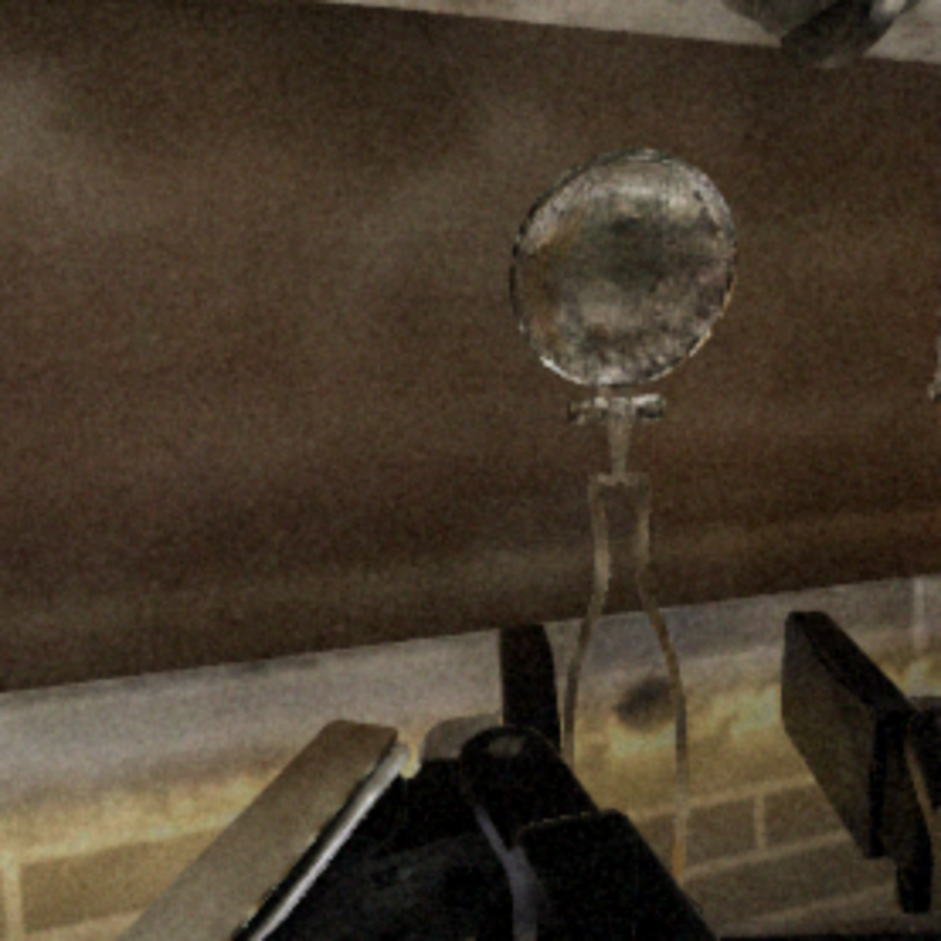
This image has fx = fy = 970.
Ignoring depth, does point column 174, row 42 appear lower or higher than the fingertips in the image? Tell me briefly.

In the image, point column 174, row 42 appears higher than the fingertips.

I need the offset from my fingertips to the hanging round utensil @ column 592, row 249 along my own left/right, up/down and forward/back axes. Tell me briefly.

I'd say 0.009 m to the left, 0.068 m up and 0.035 m forward.

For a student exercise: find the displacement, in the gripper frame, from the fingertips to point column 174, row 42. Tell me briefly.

It's 0.097 m to the left, 0.111 m up and 0.075 m forward.

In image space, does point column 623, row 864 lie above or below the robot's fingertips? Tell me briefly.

Point column 623, row 864 appears below the robot's fingertips in the photo.

